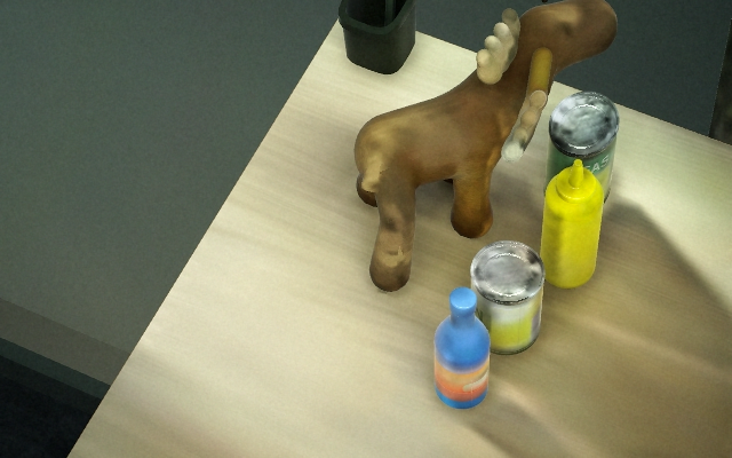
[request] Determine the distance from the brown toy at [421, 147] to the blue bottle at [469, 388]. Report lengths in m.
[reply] Approximately 0.15 meters
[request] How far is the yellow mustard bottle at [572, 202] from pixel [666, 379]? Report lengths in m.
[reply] Approximately 0.13 meters
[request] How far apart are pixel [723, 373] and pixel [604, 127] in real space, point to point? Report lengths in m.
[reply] Approximately 0.17 meters
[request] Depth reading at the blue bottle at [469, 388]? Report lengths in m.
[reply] Approximately 1.21 meters
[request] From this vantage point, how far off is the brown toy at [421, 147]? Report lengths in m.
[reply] Approximately 1.24 meters
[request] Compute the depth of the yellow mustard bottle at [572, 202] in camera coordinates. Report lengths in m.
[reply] Approximately 1.20 meters
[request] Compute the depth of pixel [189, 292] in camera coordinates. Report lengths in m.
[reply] Approximately 1.29 meters
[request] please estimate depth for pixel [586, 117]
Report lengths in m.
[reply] Approximately 1.27 meters
